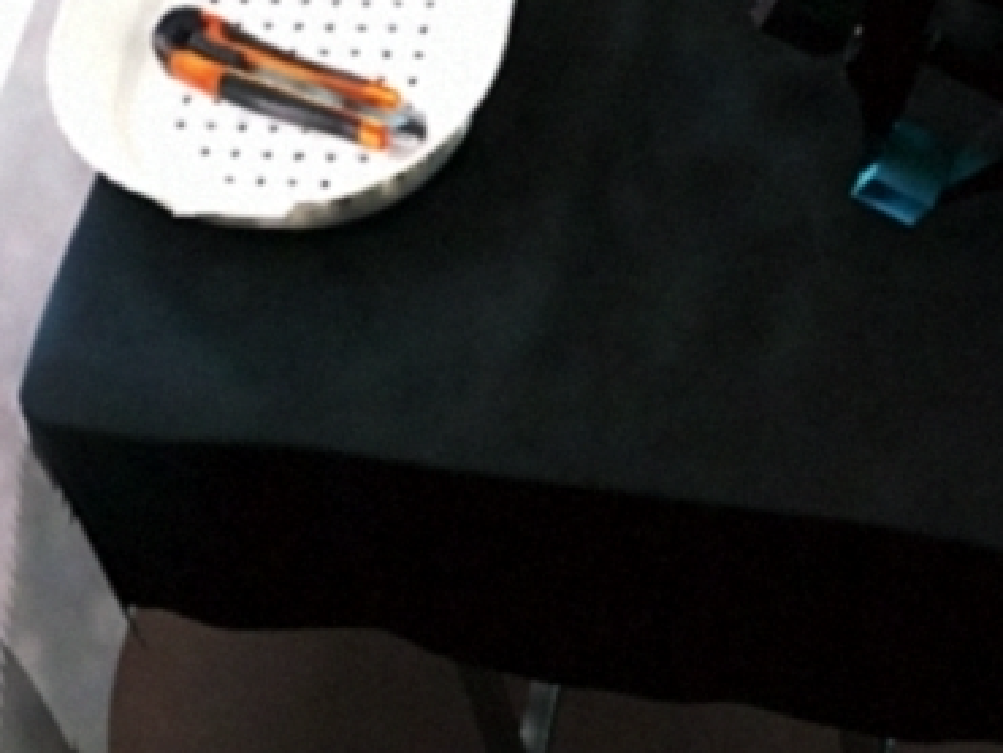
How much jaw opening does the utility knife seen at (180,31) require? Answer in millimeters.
34
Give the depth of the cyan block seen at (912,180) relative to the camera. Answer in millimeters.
1048
